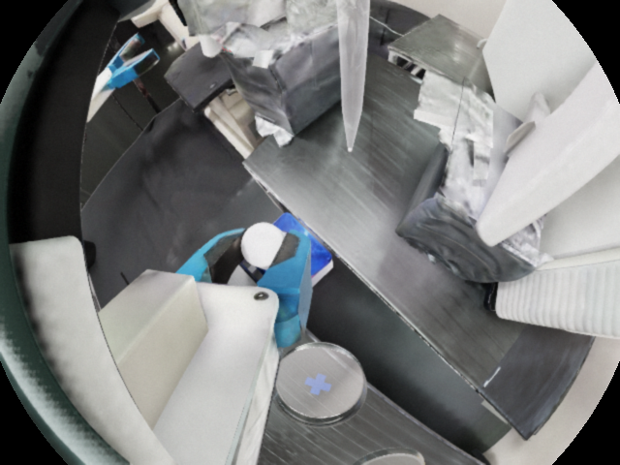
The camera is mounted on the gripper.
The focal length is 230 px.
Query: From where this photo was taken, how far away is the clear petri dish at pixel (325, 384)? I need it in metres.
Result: Depth: 0.191 m.
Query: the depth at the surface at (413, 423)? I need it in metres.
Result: Depth: 0.170 m.
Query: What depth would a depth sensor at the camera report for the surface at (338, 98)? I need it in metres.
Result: Its depth is about 0.244 m.
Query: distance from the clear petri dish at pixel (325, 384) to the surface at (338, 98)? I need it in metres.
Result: roughly 0.313 m
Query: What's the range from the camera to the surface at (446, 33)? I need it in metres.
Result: About 0.276 m from the camera.
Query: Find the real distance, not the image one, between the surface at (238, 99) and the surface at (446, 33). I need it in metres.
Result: About 0.423 m apart.
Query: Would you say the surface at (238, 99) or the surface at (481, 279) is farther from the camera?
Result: It's the surface at (238, 99).
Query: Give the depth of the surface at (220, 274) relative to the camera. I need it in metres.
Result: Roughly 0.153 m.
